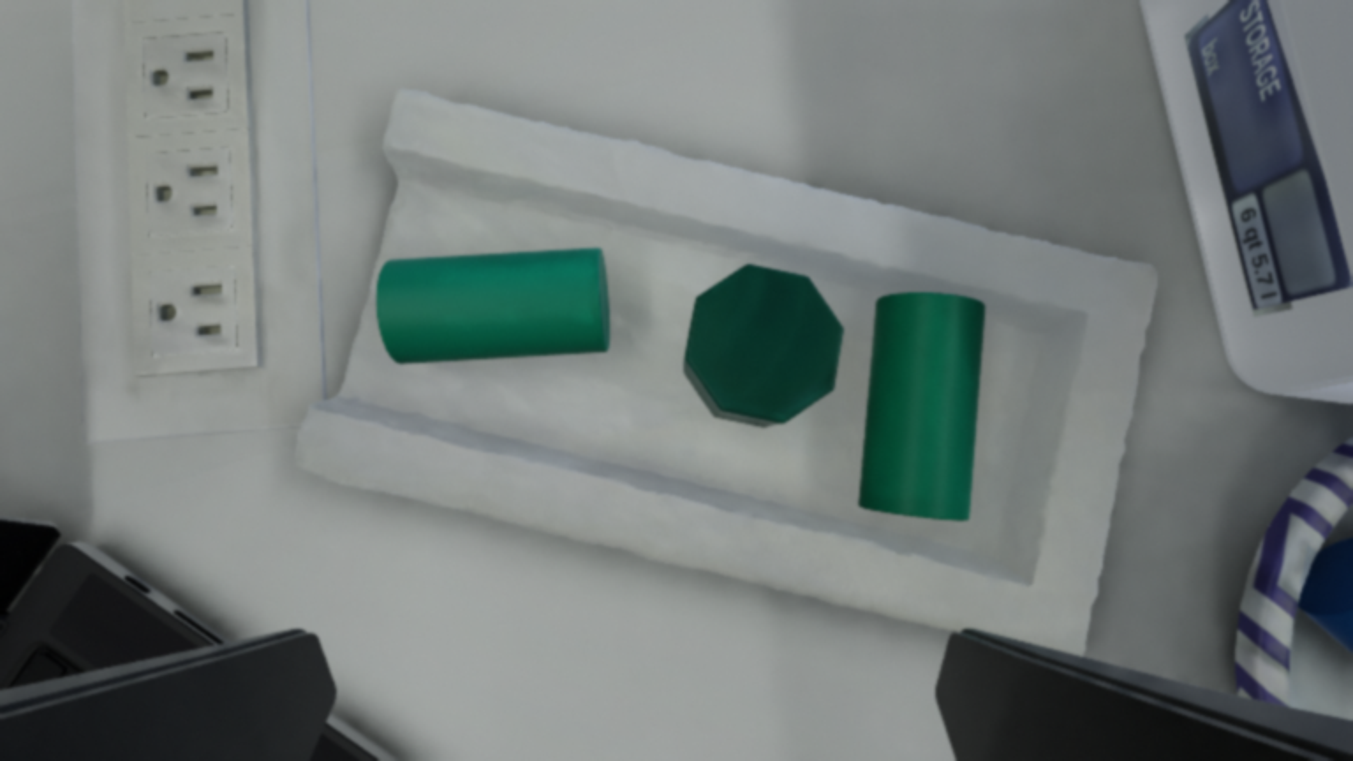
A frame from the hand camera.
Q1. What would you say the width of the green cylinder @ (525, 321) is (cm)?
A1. The green cylinder @ (525, 321): about 2.9 centimetres.

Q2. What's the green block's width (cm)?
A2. Around 3.8 centimetres, I'd say.

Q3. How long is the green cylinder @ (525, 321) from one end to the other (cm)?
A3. About 6.1 centimetres, I think.

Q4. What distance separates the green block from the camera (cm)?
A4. Roughly 18.9 centimetres.

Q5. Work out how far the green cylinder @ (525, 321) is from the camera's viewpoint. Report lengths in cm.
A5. Roughly 20.3 centimetres from the viewpoint.

